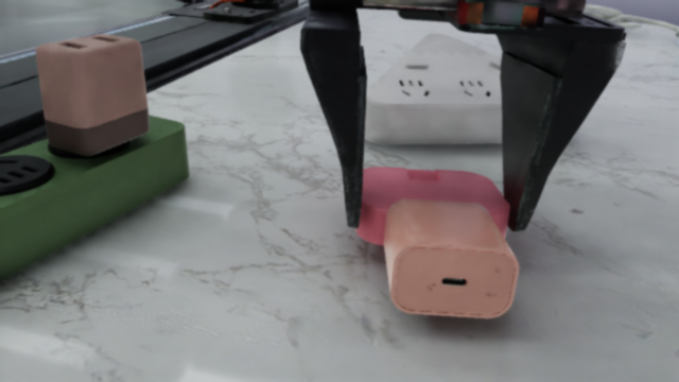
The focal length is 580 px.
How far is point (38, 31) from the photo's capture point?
2.050 ft

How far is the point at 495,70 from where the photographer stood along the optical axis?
0.411 metres

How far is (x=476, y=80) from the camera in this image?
1.299 feet

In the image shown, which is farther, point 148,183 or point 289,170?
point 289,170

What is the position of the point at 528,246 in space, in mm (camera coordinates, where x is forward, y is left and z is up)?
(267, -87, -26)

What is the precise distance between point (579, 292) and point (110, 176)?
8.19 inches

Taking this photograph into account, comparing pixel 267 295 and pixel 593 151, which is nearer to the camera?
pixel 267 295

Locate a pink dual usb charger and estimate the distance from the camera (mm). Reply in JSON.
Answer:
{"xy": [84, 113], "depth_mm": 244}

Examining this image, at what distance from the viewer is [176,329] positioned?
20.3 cm

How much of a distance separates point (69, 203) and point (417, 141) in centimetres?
21.5

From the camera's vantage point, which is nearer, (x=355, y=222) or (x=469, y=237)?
(x=469, y=237)

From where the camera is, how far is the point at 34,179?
9.15 inches

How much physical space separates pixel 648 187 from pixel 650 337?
0.497 feet

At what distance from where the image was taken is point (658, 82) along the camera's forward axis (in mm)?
573

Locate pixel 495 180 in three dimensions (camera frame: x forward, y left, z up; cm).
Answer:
(33.4, -9.0, 0.6)

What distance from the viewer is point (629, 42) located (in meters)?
0.765

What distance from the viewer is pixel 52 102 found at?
0.247 m

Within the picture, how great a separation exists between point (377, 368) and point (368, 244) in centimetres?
7.9
